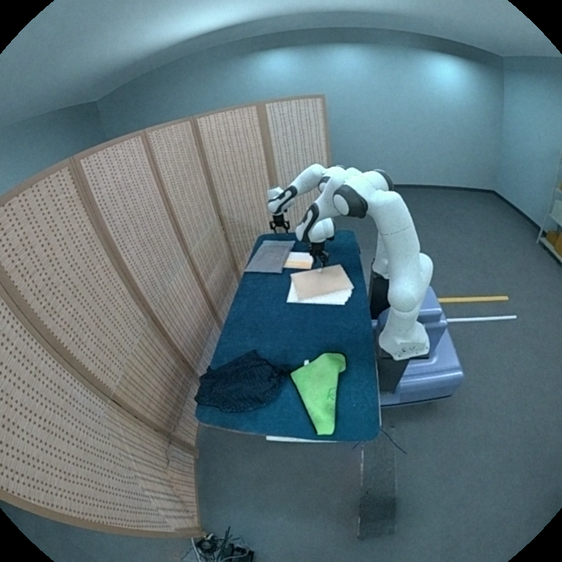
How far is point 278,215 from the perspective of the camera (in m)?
1.56

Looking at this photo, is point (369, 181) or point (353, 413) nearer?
point (369, 181)

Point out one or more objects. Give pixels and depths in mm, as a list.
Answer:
- grey pouch (268, 256): 1547 mm
- green cloth (320, 391): 841 mm
- dark cloth bag (263, 377): 905 mm

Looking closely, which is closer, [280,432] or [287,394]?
[280,432]

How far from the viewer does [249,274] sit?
1472mm

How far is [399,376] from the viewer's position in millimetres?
1002

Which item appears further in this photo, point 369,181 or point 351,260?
point 351,260

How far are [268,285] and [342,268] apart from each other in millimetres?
420

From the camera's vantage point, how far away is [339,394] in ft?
2.72

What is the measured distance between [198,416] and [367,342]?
747 millimetres

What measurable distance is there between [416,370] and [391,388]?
8.88 inches

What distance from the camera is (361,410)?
76.6 centimetres

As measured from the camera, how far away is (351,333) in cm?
103.6

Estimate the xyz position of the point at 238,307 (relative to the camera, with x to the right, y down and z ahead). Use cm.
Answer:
(-21.7, 13.8, 126.5)

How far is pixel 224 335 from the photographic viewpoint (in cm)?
113.3

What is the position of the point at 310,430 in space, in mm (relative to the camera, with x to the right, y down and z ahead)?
(101, 512, 742)

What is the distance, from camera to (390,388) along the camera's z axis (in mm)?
1093

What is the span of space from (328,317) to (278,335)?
0.24 metres
